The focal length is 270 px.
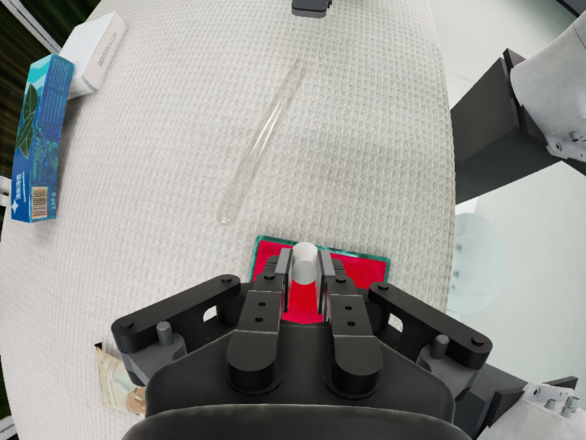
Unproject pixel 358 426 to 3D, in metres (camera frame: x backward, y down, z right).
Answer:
(-0.024, 0.024, 0.008)

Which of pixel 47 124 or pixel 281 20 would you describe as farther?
pixel 281 20

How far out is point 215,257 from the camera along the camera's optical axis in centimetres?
24.1

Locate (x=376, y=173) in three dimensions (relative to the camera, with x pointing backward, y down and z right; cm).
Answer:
(-25.4, -4.5, 8.2)

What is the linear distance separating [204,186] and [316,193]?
0.353 ft

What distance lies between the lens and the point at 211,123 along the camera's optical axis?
0.262m

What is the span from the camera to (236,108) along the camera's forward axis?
0.265m

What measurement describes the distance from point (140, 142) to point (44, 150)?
131mm

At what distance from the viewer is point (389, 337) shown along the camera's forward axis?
10.4 cm

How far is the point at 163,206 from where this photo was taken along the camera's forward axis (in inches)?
9.78

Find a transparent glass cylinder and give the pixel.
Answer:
(290,88)

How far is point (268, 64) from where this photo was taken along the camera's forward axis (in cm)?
27.4

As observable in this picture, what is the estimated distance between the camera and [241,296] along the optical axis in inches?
4.28

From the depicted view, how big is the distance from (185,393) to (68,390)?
358 mm

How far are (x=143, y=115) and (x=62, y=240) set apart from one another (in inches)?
7.17

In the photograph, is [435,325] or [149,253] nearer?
[435,325]

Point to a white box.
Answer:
[91, 46]

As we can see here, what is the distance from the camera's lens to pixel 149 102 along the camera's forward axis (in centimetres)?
26.8

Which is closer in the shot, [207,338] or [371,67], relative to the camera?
[207,338]

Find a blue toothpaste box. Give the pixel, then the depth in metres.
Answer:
(36, 178), 0.209 metres
